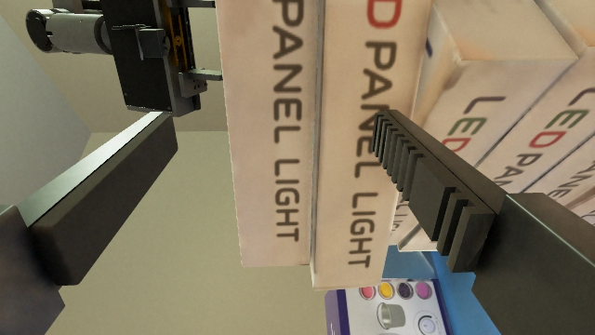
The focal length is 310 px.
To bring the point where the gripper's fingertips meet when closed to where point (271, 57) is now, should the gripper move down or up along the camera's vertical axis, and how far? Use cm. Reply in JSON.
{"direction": "up", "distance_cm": 3.0}

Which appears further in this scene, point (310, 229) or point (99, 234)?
point (310, 229)

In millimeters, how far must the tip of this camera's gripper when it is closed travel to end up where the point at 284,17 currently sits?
45

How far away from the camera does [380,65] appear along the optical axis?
11.1 cm

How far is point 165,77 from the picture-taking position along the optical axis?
1.078 ft

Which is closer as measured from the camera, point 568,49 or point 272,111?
point 568,49

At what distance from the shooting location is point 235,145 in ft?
0.432

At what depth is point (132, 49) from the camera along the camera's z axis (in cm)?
32.9

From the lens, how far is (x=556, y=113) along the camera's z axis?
11.2 cm

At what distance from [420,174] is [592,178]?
151 millimetres

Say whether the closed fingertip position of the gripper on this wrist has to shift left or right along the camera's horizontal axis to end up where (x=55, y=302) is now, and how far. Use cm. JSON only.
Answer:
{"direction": "left", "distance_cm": 3.1}

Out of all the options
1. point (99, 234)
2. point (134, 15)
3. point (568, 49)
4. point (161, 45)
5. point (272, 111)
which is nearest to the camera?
point (99, 234)

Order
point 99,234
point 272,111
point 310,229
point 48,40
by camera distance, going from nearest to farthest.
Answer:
point 99,234
point 272,111
point 310,229
point 48,40

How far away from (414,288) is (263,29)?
46.0 cm

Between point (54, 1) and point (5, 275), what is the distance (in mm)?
521

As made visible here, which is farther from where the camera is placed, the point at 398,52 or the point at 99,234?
the point at 398,52

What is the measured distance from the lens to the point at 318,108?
0.125m

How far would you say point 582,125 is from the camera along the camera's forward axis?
0.118 metres

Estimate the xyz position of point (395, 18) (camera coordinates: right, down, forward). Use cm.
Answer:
(3.3, -5.1, 10.4)

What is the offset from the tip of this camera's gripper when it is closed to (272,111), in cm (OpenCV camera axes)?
(-0.4, -1.2, 3.0)

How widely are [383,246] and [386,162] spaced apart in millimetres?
80

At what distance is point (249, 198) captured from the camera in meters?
0.145

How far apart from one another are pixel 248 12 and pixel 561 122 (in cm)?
12.3

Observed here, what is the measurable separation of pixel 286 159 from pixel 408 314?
1.343 ft

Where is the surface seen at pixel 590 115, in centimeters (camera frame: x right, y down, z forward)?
(10.8, -1.9, 11.3)

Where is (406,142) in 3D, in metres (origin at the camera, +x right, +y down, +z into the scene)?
(0.026, -0.006, 0.073)

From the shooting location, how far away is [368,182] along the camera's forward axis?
0.437 feet
